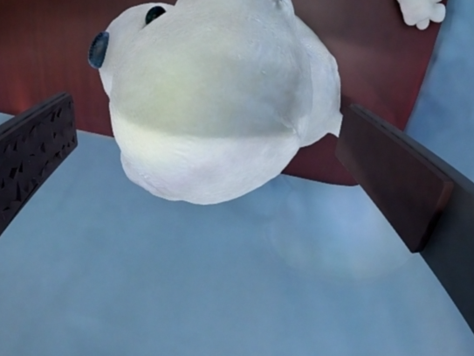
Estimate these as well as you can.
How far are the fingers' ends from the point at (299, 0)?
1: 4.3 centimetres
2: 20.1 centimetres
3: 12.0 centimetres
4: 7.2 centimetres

2

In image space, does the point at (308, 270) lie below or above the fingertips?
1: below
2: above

1

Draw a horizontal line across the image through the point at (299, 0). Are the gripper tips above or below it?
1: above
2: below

2

